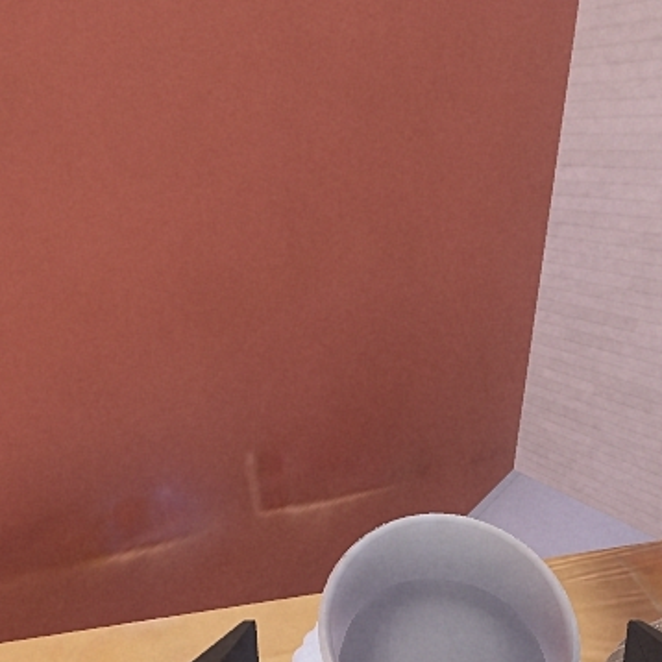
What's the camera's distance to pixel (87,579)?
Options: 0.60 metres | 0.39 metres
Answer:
0.60 metres
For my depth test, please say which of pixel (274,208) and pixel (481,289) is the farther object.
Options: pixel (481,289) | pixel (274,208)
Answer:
pixel (481,289)
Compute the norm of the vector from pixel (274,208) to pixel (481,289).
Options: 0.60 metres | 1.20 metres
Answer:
0.60 metres
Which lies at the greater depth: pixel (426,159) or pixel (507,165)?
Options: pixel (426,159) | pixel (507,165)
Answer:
pixel (507,165)
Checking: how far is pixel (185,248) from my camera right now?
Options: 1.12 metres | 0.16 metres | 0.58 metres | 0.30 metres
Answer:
0.58 metres
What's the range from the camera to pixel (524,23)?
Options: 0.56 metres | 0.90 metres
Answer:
0.90 metres
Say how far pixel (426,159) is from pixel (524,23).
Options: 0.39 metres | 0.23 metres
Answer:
0.39 metres
